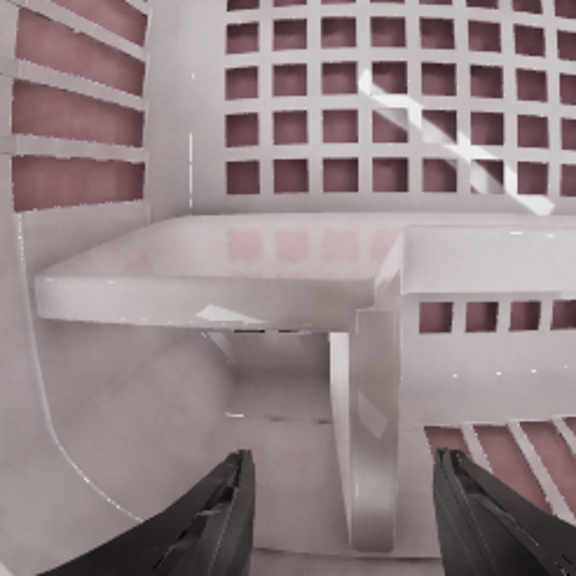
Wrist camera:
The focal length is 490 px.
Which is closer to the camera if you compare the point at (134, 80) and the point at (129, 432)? the point at (129, 432)
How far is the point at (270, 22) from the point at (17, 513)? 190 mm
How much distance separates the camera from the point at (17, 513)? 99 mm
